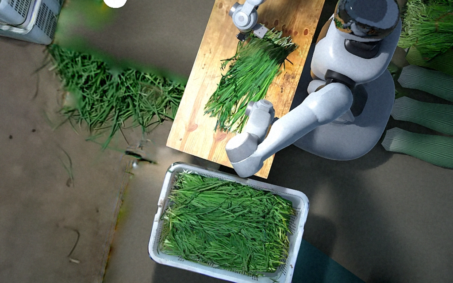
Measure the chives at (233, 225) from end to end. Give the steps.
True size ≈ 61.3 cm
Edges: (165, 209), (288, 239)
Apparent size = √((288 − 165)² + (239 − 209)²) = 127 px
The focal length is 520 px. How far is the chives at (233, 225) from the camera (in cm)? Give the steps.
Distance = focal length × true size ÷ apparent size = 520 × 61.3 ÷ 127 = 251.0 cm
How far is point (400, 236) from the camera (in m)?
2.770
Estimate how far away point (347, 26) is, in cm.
143.5
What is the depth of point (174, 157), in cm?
284.0
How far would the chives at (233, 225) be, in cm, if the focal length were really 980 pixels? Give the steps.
Distance = focal length × true size ÷ apparent size = 980 × 61.3 ÷ 127 = 473.0 cm
